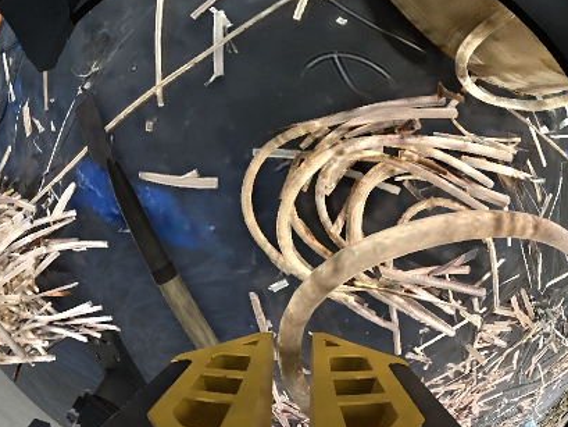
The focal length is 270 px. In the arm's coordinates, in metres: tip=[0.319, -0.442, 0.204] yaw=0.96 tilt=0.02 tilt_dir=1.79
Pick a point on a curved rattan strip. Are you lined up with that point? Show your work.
Curved rattan strip: pixel (288, 252)
Where the gripper would land: (295, 224)
Gap right in the image ~ -0.005 m
Gap up in the image ~ -0.015 m
Image right, in the arm's axes = (cos(yaw), sin(yaw)) = (cos(0.96), sin(0.96)) = (0.574, 0.819)
Image up, in the arm's axes = (-sin(yaw), cos(yaw)) = (-0.819, 0.574)
Move = gap right * image right + gap up * image up = -0.005 * (0.574, 0.819) + (-0.015) * (-0.819, 0.574) = (0.009, -0.013) m
New position = tip + move = (0.319, -0.442) + (0.009, -0.013) = (0.328, -0.455) m
Distance to move = sqrt(0.009**2 + (-0.013)**2) = 0.016 m
Lined up (within 0.02 m)? 0.016 < 0.02, so yes
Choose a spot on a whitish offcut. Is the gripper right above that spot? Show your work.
Whitish offcut: pixel (222, 24)
Where the gripper would land: (295, 224)
Gap right in the image ~ -0.064 m
Gap up in the image ~ 0.179 m
Image right, in the arm's axes = (cos(yaw), sin(yaw)) = (cos(0.96), sin(0.96)) = (0.574, 0.819)
Image up, in the arm's axes = (-sin(yaw), cos(yaw)) = (-0.819, 0.574)
Move = gap right * image right + gap up * image up = -0.064 * (0.574, 0.819) + 0.179 * (-0.819, 0.574) = (-0.183, 0.050) m
New position = tip + move = (0.319, -0.442) + (-0.183, 0.050) = (0.136, -0.392) m
Distance to move = sqrt((-0.183)**2 + 0.050**2) = 0.190 m
Lined up (within 0.02 m)? 0.190 >= 0.02, so no
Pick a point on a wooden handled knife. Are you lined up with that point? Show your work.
Wooden handled knife: pixel (152, 253)
Where the gripper would land: (295, 224)
Gap right in the image ~ -0.139 m
Gap up in the image ~ -0.032 m
Image right, in the arm's axes = (cos(yaw), sin(yaw)) = (cos(0.96), sin(0.96)) = (0.574, 0.819)
Image up, in the arm's axes = (-sin(yaw), cos(yaw)) = (-0.819, 0.574)
Move = gap right * image right + gap up * image up = -0.139 * (0.574, 0.819) + (-0.032) * (-0.819, 0.574) = (-0.054, -0.132) m
New position = tip + move = (0.319, -0.442) + (-0.054, -0.132) = (0.265, -0.574) m
Distance to move = sqrt((-0.054)**2 + (-0.132)**2) = 0.143 m
Lined up (within 0.02 m)? 0.143 >= 0.02, so no
